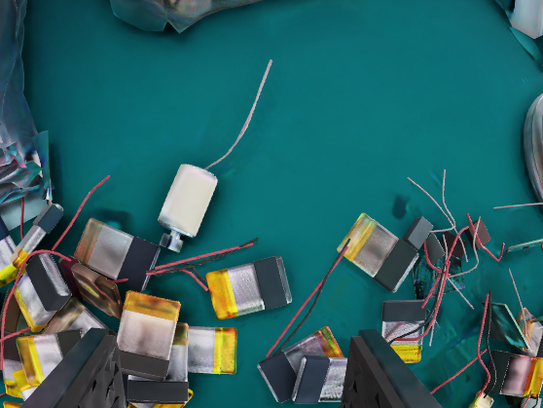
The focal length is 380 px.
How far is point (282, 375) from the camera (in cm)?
13.7
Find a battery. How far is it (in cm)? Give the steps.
Pixel: (132, 252)
Edge pixels: (107, 276), (126, 232)
Apparent span = √((126 - 107)² + (276 - 232)²) = 48 px
Actual span ≈ 1.9 cm
Depth = focal length · actual span / apparent span = 380 · 1.9 / 48 = 15.0 cm
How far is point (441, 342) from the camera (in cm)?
14.5
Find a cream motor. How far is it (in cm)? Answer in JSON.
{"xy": [190, 187], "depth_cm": 14.2}
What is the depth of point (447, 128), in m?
0.171
